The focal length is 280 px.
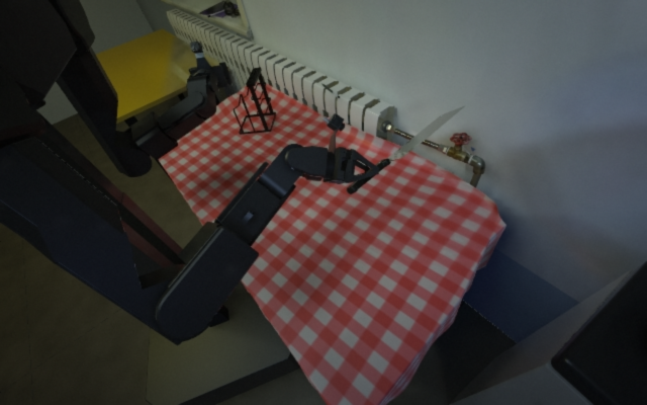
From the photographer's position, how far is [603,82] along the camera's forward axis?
0.512m

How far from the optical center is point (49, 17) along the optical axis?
0.493 m

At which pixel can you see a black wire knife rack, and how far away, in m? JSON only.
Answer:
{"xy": [252, 83], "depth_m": 0.985}

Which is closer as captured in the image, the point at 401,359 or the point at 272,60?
the point at 401,359

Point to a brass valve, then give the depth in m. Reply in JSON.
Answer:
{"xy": [476, 176], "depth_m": 0.801}

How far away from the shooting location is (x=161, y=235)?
0.879 m

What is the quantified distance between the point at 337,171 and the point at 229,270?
0.260 meters

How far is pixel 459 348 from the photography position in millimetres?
1210

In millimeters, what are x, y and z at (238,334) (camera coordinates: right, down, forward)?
(-347, 536, 1145)

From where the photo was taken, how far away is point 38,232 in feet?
1.092

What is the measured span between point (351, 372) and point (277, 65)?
3.909 feet

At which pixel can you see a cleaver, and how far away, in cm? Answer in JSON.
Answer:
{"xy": [418, 141], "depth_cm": 59.1}

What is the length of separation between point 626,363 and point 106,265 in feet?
2.453

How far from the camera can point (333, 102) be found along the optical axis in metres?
1.055

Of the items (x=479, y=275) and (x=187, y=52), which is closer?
(x=479, y=275)

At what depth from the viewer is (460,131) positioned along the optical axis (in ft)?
2.642

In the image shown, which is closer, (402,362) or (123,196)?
(402,362)

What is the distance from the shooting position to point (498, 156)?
75.8 centimetres

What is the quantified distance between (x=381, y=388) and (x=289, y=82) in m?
1.138

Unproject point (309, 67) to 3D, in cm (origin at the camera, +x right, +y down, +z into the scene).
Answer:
(-5.8, -57.7, 120.5)
